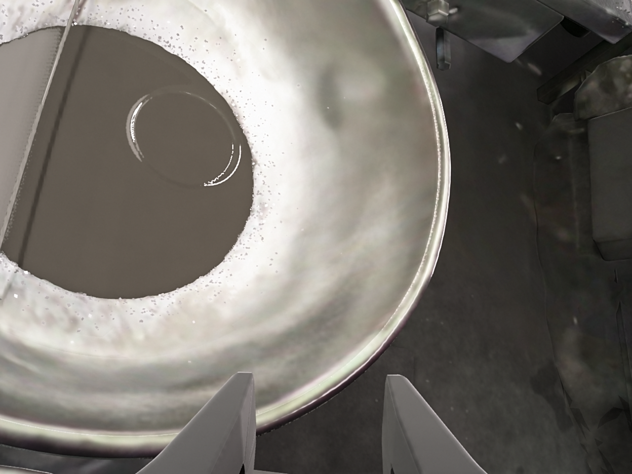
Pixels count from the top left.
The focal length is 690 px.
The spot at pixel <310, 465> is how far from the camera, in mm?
1309 mm
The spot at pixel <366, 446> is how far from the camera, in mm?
1381 mm
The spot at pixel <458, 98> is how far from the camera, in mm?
1923 mm
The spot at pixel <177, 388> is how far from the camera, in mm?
280 mm
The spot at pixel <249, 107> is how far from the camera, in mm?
402 mm
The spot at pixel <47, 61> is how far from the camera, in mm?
357 mm
